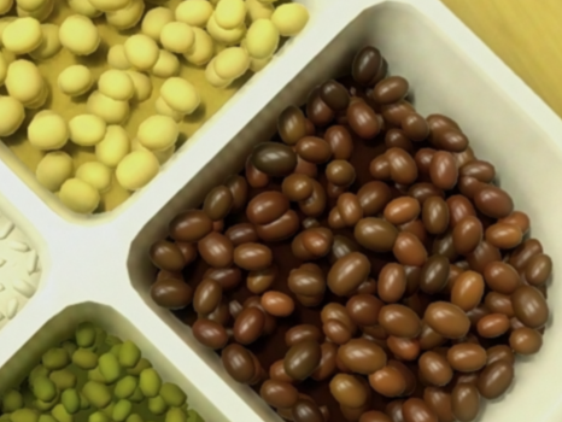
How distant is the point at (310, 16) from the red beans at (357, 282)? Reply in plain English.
The distance from the red beans at (357, 282) to the point at (310, 16) is 2.1 inches.
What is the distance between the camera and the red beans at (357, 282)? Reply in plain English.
The camera depth at the red beans at (357, 282) is 11.5 inches.
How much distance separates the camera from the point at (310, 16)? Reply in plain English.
The point at (310, 16) is at a depth of 12.1 inches.
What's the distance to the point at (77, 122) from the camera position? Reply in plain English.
The camera depth at the point at (77, 122) is 11.8 inches.
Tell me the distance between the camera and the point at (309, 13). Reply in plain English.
Relative to the camera, the point at (309, 13) sits at a depth of 12.1 inches.
